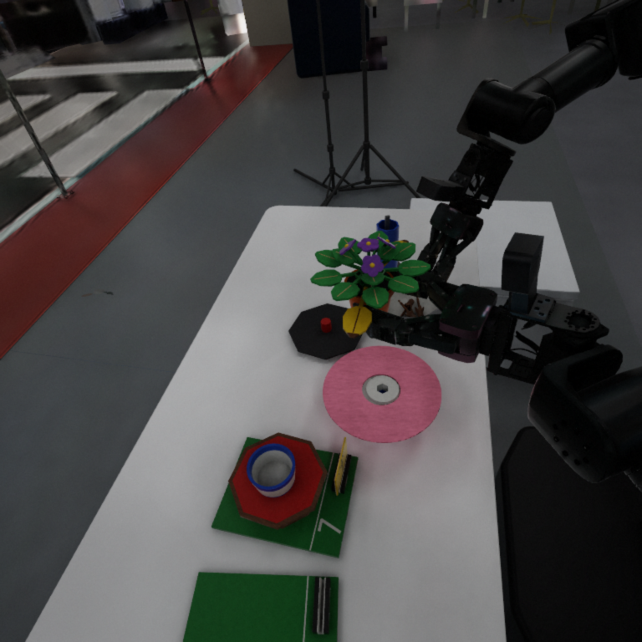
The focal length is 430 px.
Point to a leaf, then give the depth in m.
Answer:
(355,325), 0.515 m

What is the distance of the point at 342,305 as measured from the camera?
3.192 feet

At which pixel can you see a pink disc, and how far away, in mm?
(385, 419), 679 mm

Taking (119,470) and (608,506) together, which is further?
(119,470)

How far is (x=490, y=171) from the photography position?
0.761m

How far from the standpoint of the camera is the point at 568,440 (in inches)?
15.74

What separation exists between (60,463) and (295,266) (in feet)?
4.237

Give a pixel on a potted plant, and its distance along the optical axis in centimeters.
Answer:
(353,287), 53.2 centimeters

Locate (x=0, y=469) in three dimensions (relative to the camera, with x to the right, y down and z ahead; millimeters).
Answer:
(-1238, 573, 1668)

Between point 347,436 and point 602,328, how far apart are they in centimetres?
42.7

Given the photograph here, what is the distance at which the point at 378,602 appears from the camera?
562 millimetres

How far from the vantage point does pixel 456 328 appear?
488 millimetres

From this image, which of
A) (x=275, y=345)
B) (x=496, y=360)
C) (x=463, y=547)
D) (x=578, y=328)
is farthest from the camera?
(x=275, y=345)

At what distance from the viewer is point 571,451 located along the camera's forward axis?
401 mm

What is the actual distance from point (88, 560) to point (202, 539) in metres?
0.167

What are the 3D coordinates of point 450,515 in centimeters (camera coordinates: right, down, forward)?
(19.0, 28.4, 63.1)

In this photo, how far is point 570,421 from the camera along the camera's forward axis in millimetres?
390

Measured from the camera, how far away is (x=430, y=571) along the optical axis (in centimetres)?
58.2

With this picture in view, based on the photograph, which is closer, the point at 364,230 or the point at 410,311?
the point at 410,311

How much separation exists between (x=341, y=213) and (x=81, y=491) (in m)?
1.352
